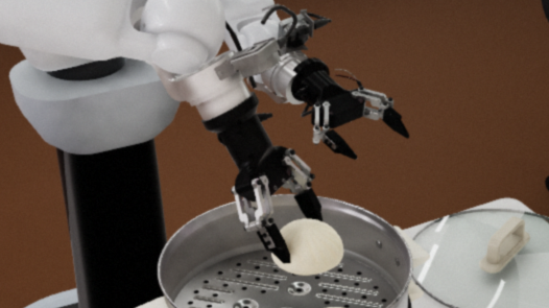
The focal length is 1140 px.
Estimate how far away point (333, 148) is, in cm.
159.2
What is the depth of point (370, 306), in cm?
138.5
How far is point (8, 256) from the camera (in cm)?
310.5
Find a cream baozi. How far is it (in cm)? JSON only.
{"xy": [318, 252], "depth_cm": 129.8}
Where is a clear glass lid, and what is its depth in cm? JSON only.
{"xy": [503, 273], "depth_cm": 163.3}
